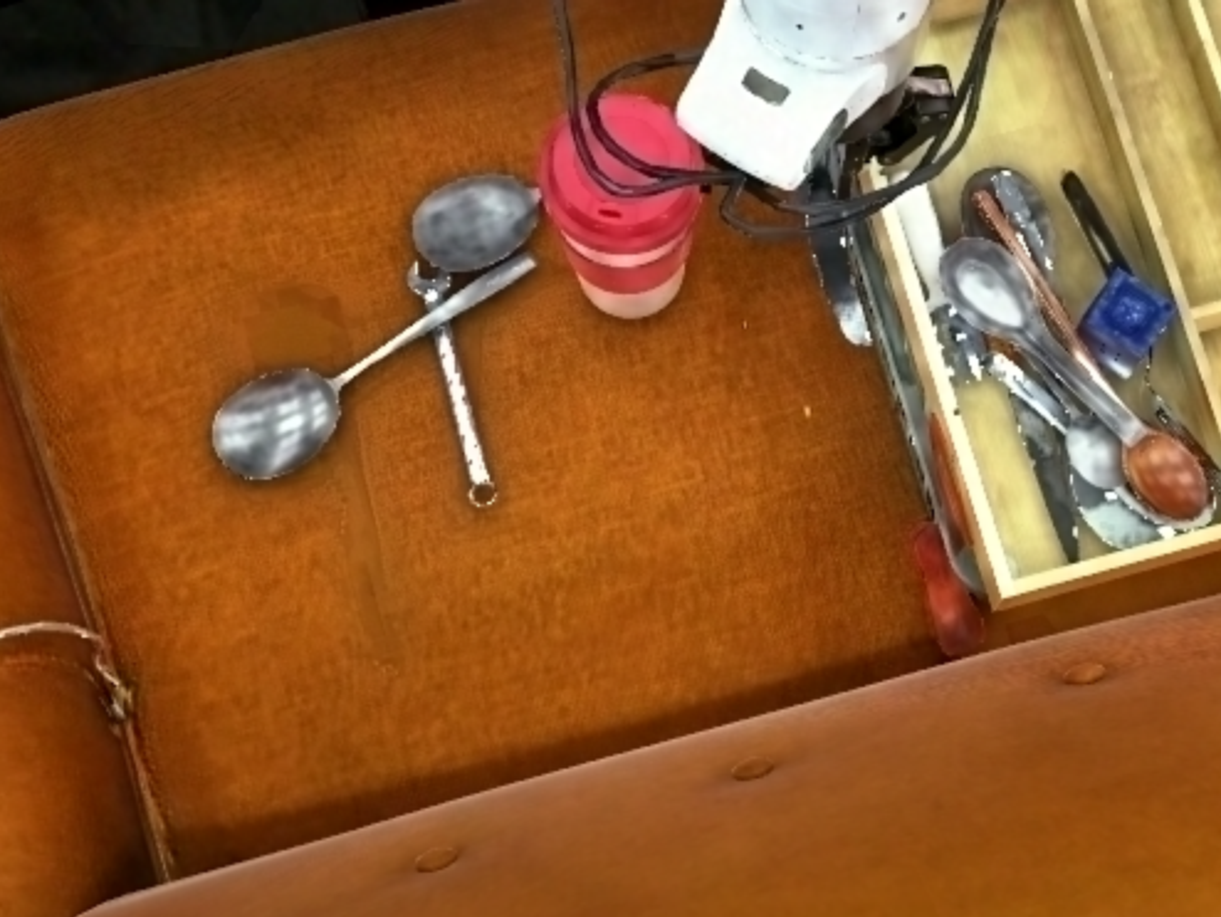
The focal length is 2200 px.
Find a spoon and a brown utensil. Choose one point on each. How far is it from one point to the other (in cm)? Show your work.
Spoon: at (972, 270), depth ~ 127.7 cm
Brown utensil: at (1172, 488), depth ~ 124.5 cm
Gap across the image ~ 16.8 cm
Depth gap = 127.7 - 124.5 = 3.2 cm
Total distance = sqrt(gap across the image**2 + depth gap**2) = sqrt(16.8**2 + 3.2**2) = 17.1 cm
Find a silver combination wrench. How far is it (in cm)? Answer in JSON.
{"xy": [451, 354], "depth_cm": 140.1}
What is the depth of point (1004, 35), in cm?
133.3
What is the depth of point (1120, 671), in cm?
114.8
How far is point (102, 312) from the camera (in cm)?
141.1
